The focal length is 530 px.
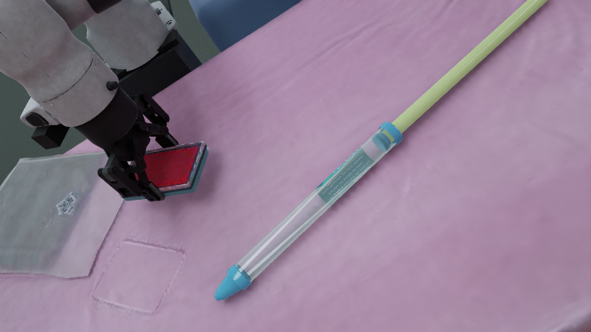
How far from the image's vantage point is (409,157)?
650 millimetres

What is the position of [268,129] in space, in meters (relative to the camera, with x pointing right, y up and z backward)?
(-0.040, 0.055, -0.796)

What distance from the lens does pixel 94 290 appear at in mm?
751

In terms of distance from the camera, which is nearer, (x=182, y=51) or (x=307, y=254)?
(x=307, y=254)

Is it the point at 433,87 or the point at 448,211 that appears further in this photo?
the point at 433,87

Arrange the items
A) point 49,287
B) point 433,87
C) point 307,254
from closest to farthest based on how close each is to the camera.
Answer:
point 307,254, point 433,87, point 49,287

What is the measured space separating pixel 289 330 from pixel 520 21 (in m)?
0.489

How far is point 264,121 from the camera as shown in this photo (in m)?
0.812

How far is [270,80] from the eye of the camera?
0.867 meters

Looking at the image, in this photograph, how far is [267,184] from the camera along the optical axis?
72.8 centimetres

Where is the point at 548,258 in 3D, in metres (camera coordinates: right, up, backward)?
(0.243, -0.089, -0.507)

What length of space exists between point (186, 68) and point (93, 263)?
48.4 cm

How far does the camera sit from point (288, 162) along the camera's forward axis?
0.736 metres

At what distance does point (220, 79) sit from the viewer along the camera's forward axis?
0.932 metres

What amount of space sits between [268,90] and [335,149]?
0.199 meters

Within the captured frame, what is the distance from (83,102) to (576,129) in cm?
55.0

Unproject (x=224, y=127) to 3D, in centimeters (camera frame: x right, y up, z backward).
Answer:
(-11.4, 6.2, -84.6)

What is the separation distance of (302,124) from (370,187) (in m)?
0.171

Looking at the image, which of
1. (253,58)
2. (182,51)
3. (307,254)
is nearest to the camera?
(307,254)

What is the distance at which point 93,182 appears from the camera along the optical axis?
0.899 meters

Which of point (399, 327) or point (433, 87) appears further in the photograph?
point (433, 87)

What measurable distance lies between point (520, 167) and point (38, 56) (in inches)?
20.81

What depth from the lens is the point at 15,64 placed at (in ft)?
1.801
